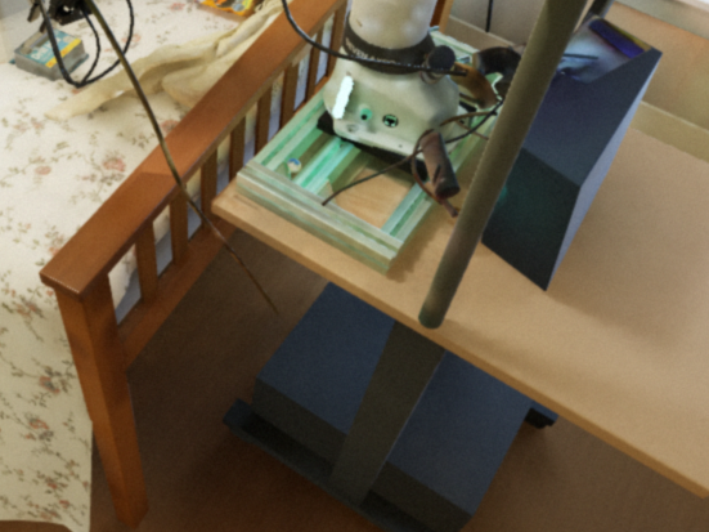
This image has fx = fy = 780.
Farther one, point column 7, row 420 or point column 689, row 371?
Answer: point column 7, row 420
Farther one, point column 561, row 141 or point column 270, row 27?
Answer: point column 270, row 27
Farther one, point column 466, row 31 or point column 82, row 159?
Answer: point column 466, row 31
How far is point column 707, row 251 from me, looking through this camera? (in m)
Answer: about 1.21 m
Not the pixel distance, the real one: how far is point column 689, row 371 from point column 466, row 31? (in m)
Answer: about 1.69 m
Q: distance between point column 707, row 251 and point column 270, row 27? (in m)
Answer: about 0.74 m
